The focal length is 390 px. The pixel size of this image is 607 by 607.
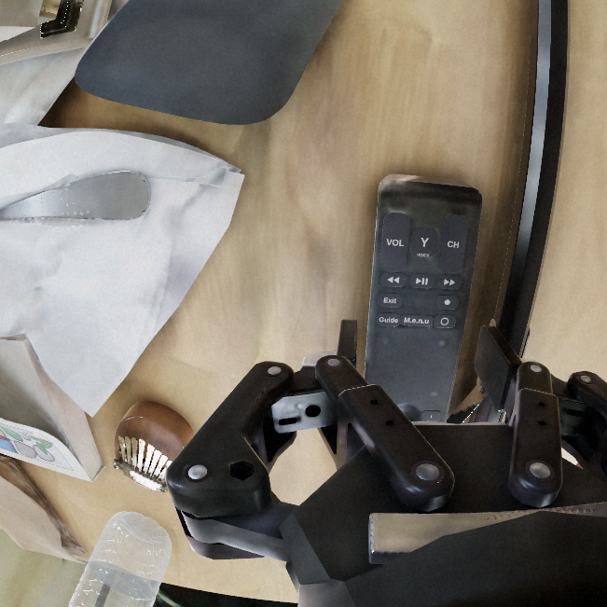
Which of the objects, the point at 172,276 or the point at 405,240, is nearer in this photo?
the point at 405,240

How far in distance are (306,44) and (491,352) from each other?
0.137 metres

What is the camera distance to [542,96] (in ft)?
0.400

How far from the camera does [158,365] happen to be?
215 mm

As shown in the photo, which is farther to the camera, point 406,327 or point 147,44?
point 406,327

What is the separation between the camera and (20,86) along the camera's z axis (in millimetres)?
157

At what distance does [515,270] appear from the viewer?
0.495ft

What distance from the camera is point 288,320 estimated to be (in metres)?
0.196

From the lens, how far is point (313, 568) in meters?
0.057

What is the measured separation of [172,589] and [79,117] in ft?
2.349

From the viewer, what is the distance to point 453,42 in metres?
0.137

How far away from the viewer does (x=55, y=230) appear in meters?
0.180

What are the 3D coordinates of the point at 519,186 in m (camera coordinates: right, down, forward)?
(0.091, -0.053, 0.144)

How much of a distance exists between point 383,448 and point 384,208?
10.6cm

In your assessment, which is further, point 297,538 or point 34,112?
point 34,112

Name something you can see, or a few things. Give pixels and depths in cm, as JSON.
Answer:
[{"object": "white napkin", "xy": [88, 336], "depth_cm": 19.6}, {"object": "black remote", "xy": [415, 245], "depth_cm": 15.7}, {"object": "long black stick", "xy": [540, 208], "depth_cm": 13.7}, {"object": "metal fork", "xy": [102, 197], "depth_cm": 17.6}, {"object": "flat brown paper bag", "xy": [11, 486], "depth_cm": 25.5}, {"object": "stapler", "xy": [84, 7], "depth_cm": 13.3}]

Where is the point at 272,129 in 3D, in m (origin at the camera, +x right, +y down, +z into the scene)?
(-0.015, -0.078, 0.163)

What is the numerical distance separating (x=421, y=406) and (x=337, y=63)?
0.166 m
